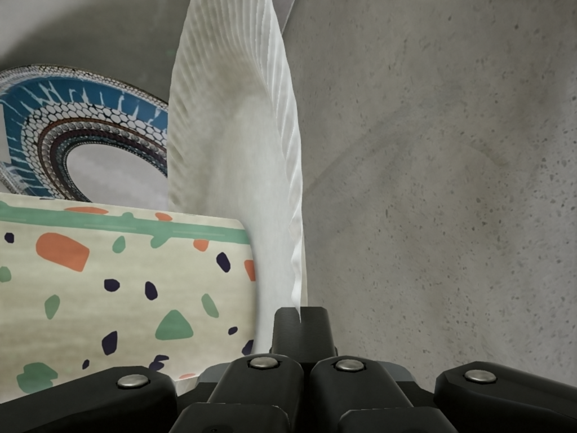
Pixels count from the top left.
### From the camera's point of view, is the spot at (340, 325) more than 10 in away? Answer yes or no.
yes

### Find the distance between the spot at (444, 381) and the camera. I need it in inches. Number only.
3.2

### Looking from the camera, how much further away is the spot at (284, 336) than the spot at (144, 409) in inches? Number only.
1.3

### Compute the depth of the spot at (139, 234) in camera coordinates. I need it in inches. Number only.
8.0

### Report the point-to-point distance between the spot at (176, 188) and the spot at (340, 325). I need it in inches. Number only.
14.0

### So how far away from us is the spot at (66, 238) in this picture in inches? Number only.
7.6

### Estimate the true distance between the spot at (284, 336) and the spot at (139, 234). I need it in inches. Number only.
4.2

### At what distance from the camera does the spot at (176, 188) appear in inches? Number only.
12.2

